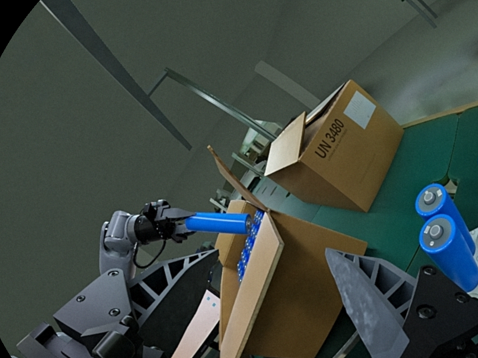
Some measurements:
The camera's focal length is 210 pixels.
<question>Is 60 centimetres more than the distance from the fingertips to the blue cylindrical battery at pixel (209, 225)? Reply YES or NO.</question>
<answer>YES</answer>
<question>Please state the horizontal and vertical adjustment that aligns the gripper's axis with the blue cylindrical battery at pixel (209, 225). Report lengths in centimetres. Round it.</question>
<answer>left 13 and down 8</answer>
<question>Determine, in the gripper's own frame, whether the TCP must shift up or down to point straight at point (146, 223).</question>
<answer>down</answer>
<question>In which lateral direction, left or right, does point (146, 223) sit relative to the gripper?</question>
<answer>left</answer>
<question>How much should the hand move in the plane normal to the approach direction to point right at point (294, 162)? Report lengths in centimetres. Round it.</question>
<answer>right 5 and up 4</answer>
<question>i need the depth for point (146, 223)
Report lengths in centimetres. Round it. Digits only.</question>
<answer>41</answer>
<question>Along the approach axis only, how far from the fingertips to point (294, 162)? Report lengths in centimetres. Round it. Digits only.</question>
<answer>39</answer>
